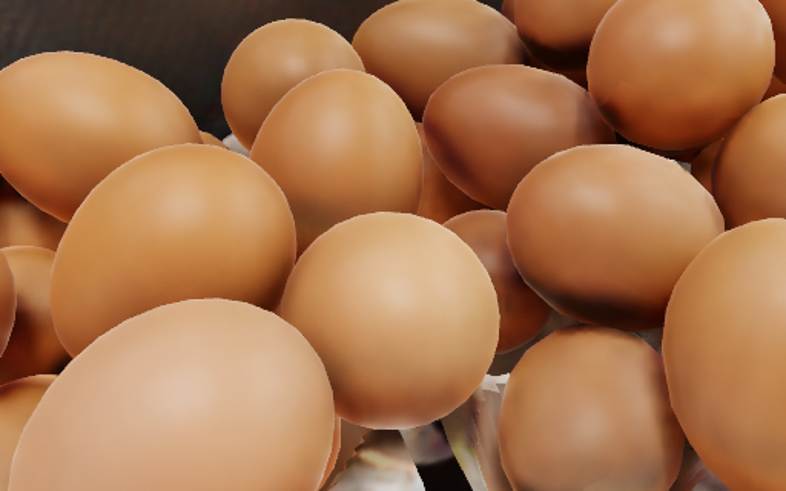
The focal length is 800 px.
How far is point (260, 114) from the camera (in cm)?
21.6
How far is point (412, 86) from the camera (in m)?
0.24
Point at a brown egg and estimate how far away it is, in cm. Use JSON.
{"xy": [358, 281], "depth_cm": 14.0}
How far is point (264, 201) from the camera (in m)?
0.16
